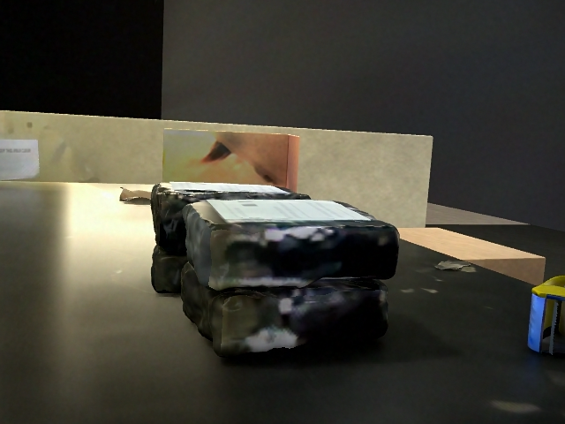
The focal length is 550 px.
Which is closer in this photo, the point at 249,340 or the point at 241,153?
the point at 249,340

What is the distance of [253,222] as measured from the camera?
47.3 cm

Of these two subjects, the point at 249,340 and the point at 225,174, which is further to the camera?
the point at 225,174

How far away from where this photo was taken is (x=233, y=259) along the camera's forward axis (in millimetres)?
455

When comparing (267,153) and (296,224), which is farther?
(267,153)

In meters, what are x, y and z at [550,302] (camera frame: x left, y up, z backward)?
(-0.290, -0.098, -0.601)

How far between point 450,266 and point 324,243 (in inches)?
18.99

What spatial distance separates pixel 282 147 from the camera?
1270mm

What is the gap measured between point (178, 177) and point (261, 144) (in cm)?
21.6

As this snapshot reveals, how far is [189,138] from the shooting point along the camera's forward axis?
4.224 feet

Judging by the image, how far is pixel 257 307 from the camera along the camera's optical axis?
0.461 meters

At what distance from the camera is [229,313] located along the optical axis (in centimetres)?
45.4

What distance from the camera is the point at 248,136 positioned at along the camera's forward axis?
4.180 ft

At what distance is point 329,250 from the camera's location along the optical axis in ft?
1.564

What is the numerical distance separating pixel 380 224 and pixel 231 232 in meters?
0.142

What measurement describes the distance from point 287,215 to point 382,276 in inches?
4.09

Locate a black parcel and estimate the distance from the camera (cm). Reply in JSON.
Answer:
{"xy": [293, 226], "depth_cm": 47.1}

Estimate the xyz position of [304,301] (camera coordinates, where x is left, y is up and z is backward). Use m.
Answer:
(-0.019, -0.080, -0.488)
